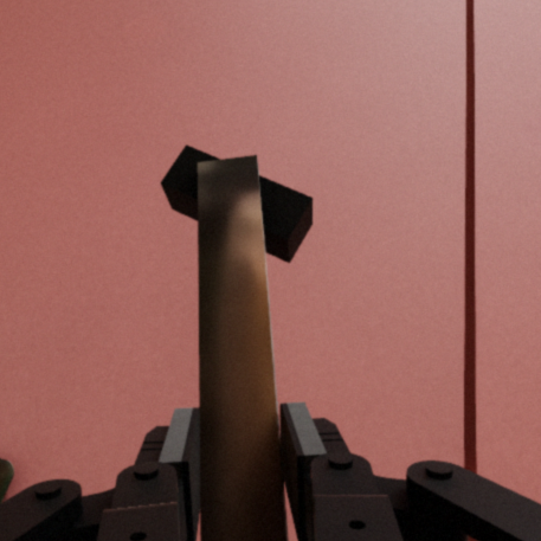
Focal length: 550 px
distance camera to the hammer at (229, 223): 187 millimeters
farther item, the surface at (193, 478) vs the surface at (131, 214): The surface at (131, 214)
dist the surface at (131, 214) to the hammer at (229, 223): 172 millimeters
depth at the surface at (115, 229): 336 millimeters
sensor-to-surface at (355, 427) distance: 267 millimeters
